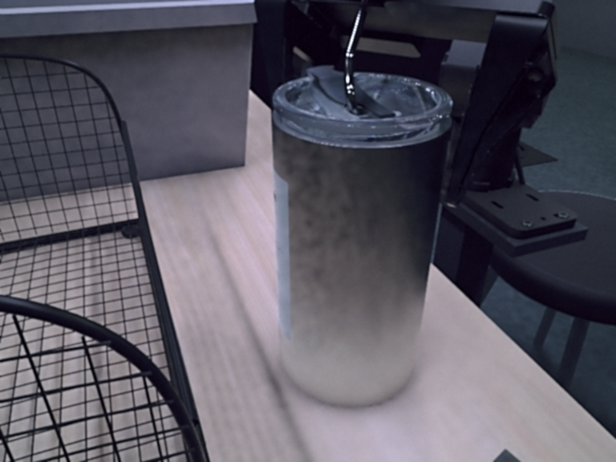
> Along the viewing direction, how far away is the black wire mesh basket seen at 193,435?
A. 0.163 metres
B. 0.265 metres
A.
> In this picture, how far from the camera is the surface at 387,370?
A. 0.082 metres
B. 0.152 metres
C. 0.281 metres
C.
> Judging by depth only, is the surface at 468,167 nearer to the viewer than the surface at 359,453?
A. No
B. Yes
B.
